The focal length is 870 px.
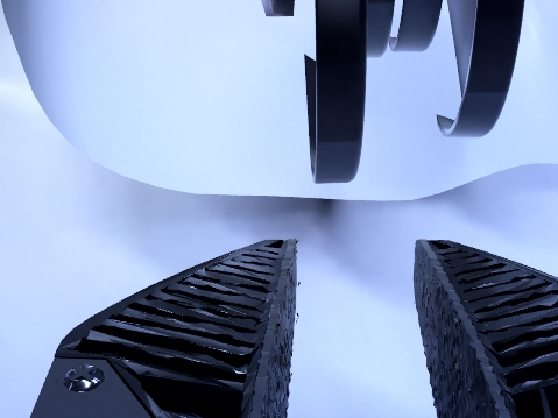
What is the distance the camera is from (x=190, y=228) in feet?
0.733

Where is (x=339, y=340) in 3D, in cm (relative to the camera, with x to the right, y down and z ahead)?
(1.4, 3.0, 19.9)

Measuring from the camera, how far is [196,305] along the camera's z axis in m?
0.121

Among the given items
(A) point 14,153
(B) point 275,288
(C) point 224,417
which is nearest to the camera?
(C) point 224,417

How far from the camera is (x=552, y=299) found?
0.119m

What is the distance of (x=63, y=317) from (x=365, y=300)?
71 millimetres

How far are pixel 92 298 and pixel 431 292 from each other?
0.329 ft

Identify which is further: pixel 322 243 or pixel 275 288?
pixel 322 243

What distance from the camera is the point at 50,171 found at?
23.9cm

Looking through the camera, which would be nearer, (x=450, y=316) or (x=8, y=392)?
(x=450, y=316)

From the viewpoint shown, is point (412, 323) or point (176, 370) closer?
point (176, 370)

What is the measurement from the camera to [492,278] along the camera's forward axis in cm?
12.7

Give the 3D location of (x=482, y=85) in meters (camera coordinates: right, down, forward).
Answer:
(0.045, -0.027, 0.189)

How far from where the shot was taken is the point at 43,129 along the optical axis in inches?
9.86

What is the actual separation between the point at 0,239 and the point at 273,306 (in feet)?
0.412

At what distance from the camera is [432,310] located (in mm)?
135

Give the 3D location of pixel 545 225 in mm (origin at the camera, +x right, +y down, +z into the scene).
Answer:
(68, 4, 220)

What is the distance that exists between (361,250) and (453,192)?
0.105 ft

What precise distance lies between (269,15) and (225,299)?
0.558 ft

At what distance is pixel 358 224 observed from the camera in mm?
223

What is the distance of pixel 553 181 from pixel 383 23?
63 millimetres

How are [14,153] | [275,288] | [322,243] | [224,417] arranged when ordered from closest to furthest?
[224,417] < [275,288] < [322,243] < [14,153]

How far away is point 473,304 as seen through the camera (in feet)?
0.390
